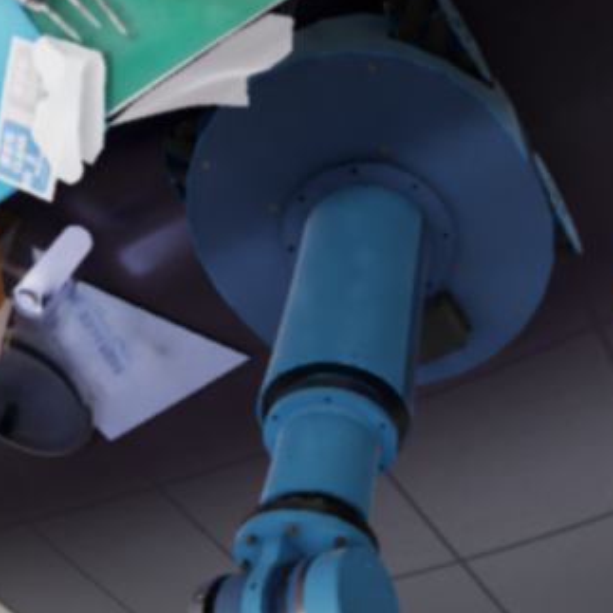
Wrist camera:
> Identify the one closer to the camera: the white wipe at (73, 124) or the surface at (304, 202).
white wipe at (73, 124)
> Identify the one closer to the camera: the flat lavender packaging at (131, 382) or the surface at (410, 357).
surface at (410, 357)
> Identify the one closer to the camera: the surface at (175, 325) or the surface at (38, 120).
surface at (38, 120)
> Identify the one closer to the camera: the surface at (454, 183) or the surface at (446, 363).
surface at (454, 183)
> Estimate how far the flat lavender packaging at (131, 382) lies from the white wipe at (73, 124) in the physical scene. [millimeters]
1376
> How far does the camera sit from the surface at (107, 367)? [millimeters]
1675
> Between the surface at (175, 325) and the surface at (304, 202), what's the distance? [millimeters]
632
